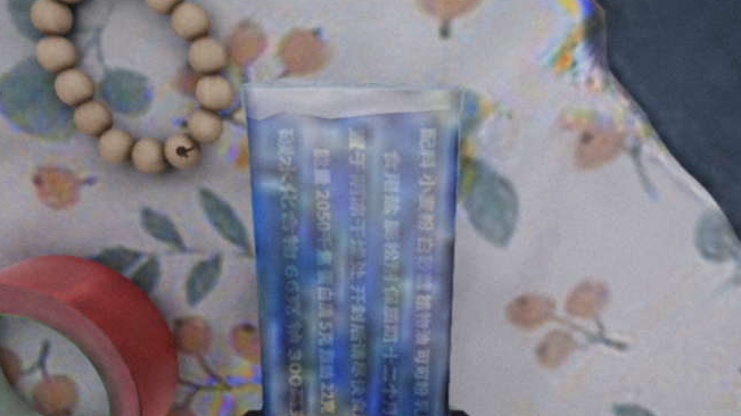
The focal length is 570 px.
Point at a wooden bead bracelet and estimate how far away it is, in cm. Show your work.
Position in the image: (191, 23)
Edge pixels: (62, 101), (208, 13)
Apparent span = sqrt((208 - 62)**2 + (101 - 13)**2) = 170 px
Real span ~ 6.9 cm
Distance from the camera = focal length * real span / apparent span = 570 * 6.9 / 170 = 23.1 cm
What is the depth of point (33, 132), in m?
0.240
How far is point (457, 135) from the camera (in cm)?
12.9
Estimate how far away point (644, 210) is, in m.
0.241
